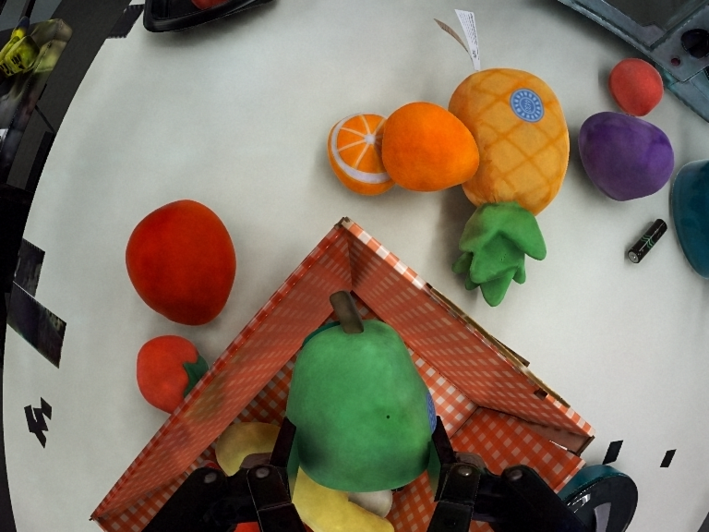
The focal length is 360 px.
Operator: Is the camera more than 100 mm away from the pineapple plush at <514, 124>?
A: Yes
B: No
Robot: A
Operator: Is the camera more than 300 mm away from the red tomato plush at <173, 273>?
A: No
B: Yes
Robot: A
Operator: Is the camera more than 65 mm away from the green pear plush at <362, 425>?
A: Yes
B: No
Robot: A
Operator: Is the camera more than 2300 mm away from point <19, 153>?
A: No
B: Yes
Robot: A
